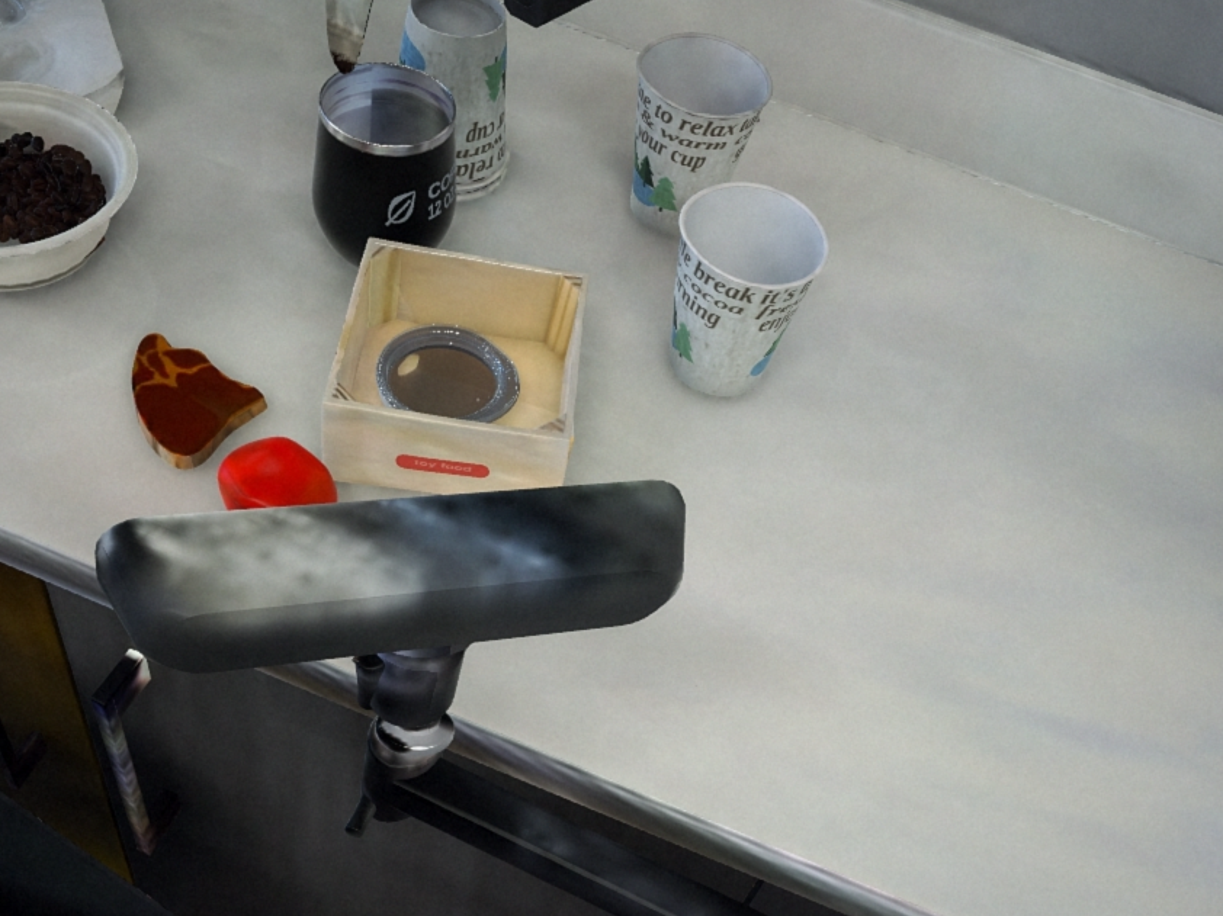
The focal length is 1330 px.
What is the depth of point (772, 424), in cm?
83.7
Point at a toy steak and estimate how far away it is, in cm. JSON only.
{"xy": [217, 404], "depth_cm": 75.3}
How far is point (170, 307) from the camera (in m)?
0.808
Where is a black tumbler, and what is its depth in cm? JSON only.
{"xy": [362, 158], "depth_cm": 76.7}
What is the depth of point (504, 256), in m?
0.888
